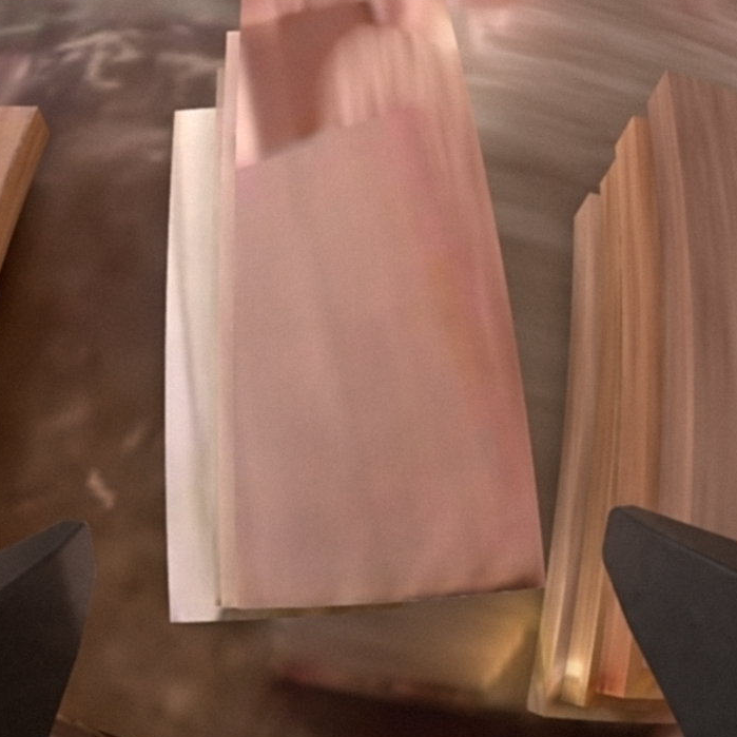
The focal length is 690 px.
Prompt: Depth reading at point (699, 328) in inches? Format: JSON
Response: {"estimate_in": 7.2}

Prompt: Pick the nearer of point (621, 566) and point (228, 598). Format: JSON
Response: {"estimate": "point (621, 566)"}

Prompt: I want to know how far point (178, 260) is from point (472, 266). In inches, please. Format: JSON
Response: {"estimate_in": 4.4}

